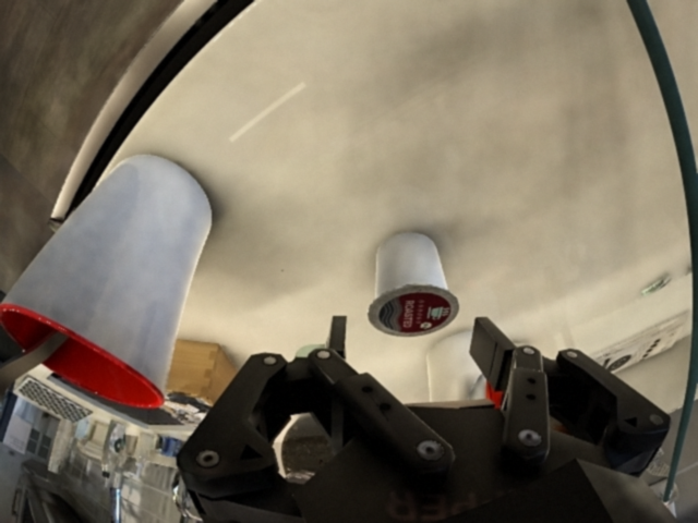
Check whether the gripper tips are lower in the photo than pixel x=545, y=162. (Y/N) Y
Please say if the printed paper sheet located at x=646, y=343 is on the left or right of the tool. Right
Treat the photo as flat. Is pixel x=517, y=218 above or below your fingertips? Above
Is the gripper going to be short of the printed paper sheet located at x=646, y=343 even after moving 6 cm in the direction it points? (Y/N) Y
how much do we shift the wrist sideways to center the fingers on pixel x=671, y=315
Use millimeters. Right 379 mm
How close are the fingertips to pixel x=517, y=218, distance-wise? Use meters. 0.097 m
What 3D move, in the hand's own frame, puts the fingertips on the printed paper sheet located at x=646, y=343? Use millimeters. Right 383 mm, down 111 mm and forward 130 mm
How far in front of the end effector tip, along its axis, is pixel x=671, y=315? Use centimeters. 9.7 cm
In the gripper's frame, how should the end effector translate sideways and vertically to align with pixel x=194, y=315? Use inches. Left 6.7 in and down 1.5 in
